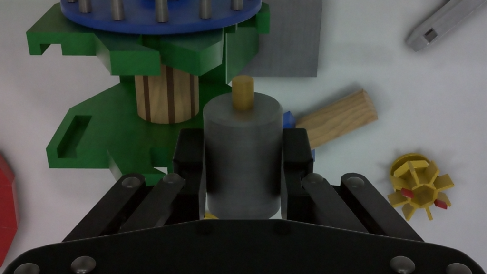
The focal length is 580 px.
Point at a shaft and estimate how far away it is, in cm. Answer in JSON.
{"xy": [453, 12], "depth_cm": 30.3}
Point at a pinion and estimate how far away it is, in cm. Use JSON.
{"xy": [416, 178], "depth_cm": 32.9}
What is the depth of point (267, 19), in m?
0.20
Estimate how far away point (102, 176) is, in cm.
36.0
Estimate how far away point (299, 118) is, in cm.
34.2
